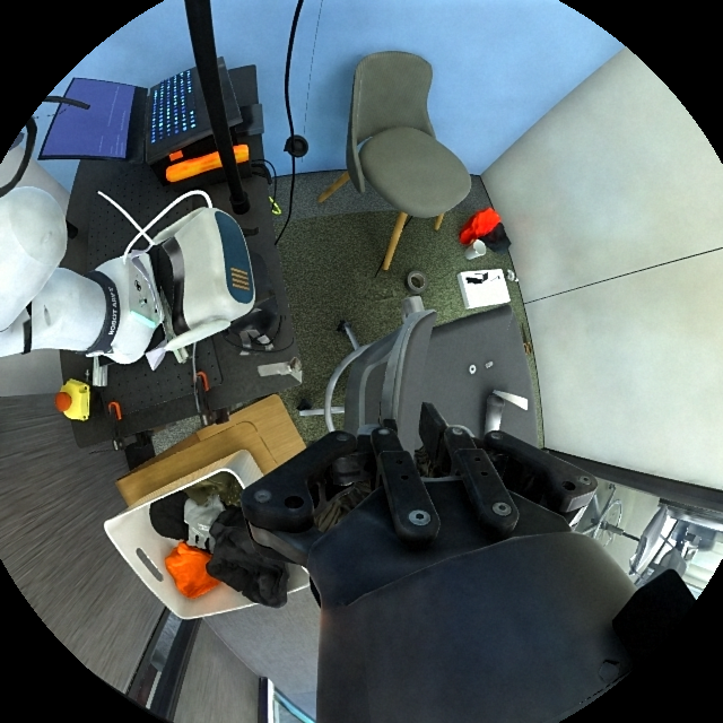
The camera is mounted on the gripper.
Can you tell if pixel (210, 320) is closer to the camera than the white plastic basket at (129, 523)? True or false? true
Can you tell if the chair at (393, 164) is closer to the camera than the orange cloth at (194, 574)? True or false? false
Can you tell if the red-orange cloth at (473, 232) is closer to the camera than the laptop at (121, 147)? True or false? false
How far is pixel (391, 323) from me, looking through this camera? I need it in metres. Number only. 1.366
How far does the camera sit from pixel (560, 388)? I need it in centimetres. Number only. 139.1
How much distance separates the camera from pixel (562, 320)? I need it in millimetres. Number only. 1296
